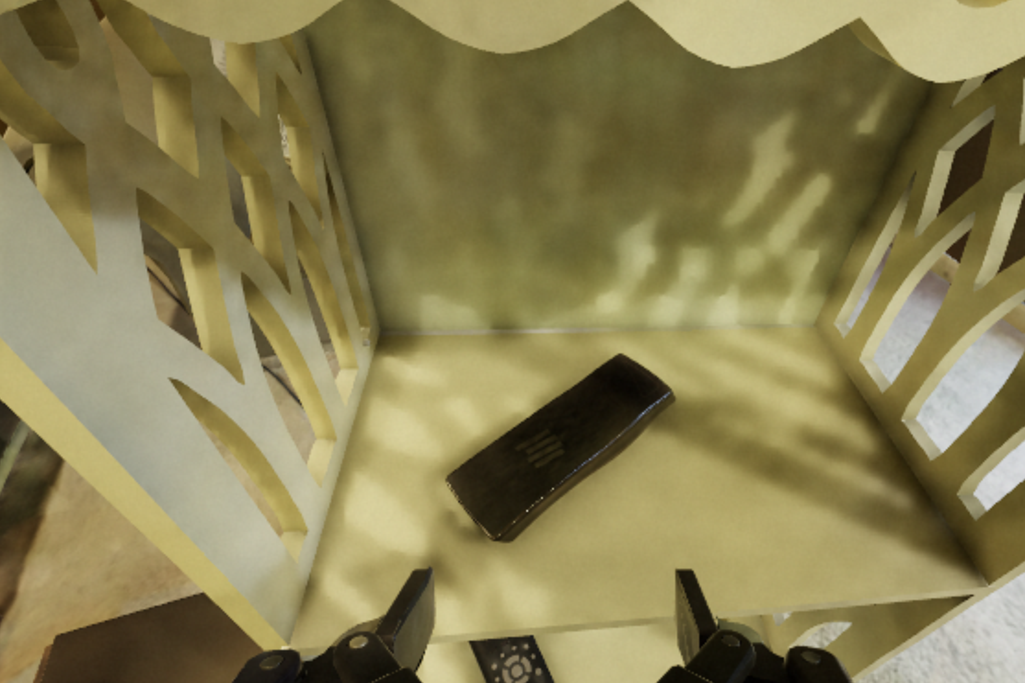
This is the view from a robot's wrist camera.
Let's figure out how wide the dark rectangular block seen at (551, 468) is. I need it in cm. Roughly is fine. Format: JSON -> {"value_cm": 5}
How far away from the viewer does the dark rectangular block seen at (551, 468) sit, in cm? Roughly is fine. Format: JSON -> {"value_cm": 30}
